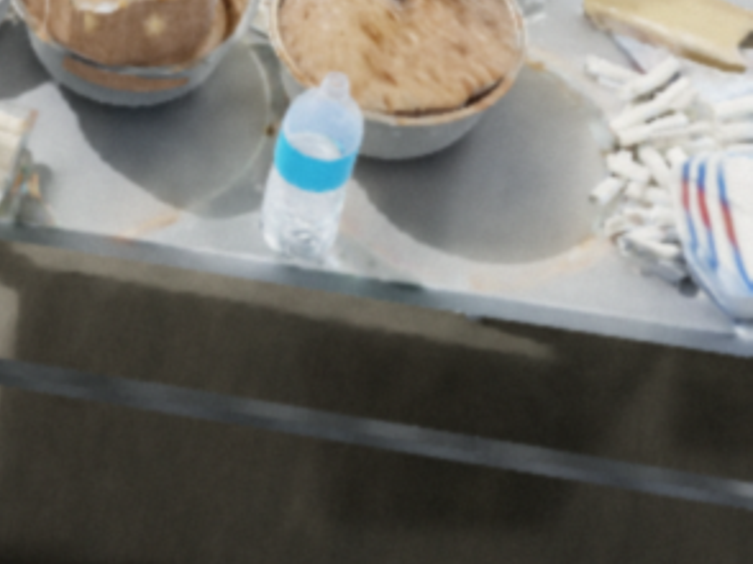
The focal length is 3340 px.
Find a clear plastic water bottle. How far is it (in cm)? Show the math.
Location: (316, 147)
Endpoints: (274, 154), (350, 174)
Apparent size = √((350 − 274)² + (174 − 154)²) = 79 px
True size ≈ 8.8 cm
Depth = focal length × true size ÷ apparent size = 3340 × 8.8 ÷ 79 = 372.1 cm
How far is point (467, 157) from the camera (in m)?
3.959
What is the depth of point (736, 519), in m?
4.434
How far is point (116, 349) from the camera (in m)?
4.518
